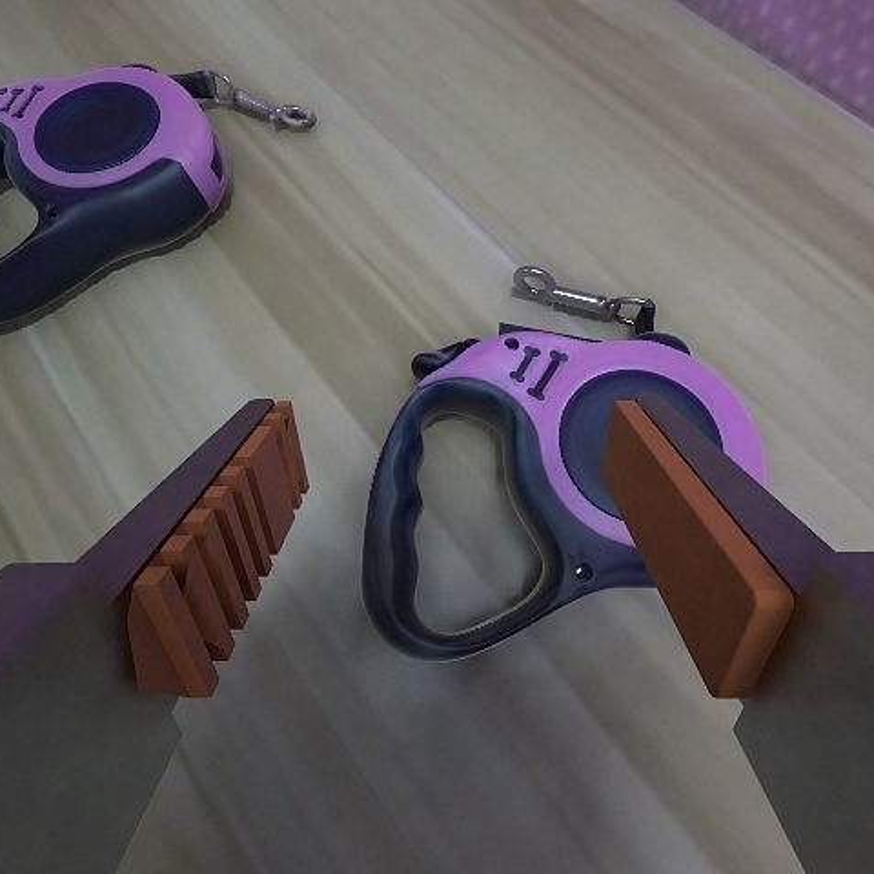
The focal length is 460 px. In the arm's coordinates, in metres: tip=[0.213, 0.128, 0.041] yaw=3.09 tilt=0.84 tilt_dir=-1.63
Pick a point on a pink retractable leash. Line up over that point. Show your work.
Pink retractable leash: at (581, 539)
Spot straight below the gripper: (455, 519)
Offset right in the image: about 0.036 m
Offset up in the image: about -0.010 m
Image right, in the arm's axes = (cos(yaw), sin(yaw)) = (cos(3.09), sin(3.09)) = (-0.999, 0.052)
Image up, in the arm's axes = (-sin(yaw), cos(yaw)) = (-0.052, -0.999)
Move = offset right * image right + offset up * image up = 0.036 * (-0.999, 0.052) + (-0.010) * (-0.052, -0.999) = (-0.035, 0.012) m
New position = tip + move = (0.213, 0.128) + (-0.035, 0.012) = (0.178, 0.140) m
Distance to move = sqrt((-0.035)^2 + 0.012^2) = 0.037 m
Already lined up (within 0.02 m)? 0.037 >= 0.02, so no
